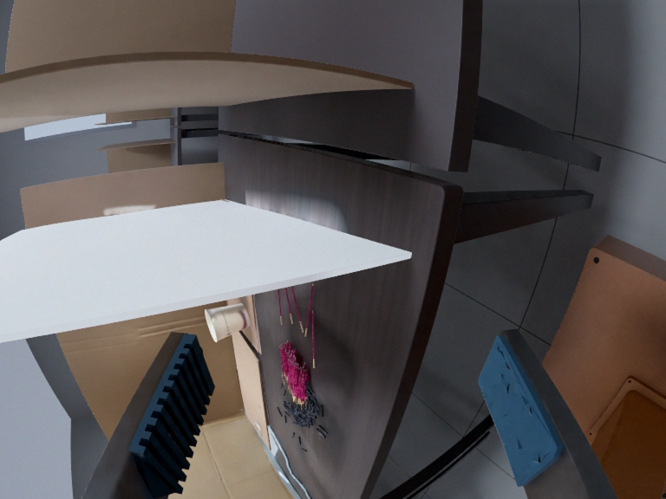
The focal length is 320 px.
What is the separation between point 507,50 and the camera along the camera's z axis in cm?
72.1

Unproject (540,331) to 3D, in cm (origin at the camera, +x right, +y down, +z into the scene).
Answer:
(63.6, 25.1, 80.1)

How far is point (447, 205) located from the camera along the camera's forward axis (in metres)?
0.206

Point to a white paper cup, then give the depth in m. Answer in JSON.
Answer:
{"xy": [223, 322], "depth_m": 0.622}

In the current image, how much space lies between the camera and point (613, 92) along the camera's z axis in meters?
0.498

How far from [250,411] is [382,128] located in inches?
35.00

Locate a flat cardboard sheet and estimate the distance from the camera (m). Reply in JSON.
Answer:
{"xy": [247, 369], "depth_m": 0.754}

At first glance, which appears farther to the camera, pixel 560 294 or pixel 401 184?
pixel 560 294

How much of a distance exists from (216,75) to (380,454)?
41.6 cm

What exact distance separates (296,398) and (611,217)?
0.842 m

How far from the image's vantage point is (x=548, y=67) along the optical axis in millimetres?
632

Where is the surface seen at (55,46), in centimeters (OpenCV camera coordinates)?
(-53.7, -39.3, 34.7)

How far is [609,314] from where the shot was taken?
428 mm

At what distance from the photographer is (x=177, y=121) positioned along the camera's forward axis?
155.3 cm

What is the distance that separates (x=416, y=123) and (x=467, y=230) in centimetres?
13.0

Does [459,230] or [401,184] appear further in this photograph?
[459,230]

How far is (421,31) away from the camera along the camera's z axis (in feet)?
0.599

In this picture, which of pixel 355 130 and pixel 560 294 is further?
pixel 560 294

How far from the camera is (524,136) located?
0.296 meters
